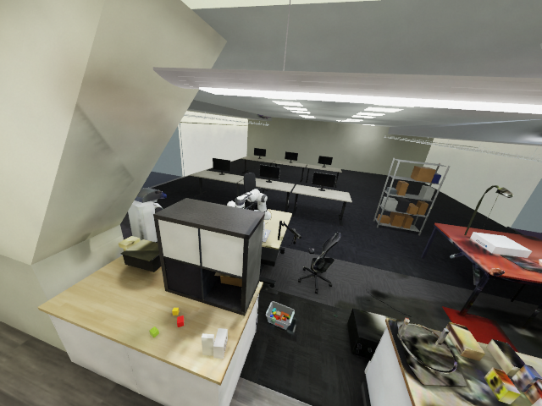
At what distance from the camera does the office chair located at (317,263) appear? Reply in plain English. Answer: 2.83 m, roughly.
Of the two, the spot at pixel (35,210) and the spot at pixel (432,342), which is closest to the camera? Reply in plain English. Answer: The nearer one is the spot at pixel (35,210).
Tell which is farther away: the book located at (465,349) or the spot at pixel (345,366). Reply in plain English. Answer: The spot at pixel (345,366), it's more distant.
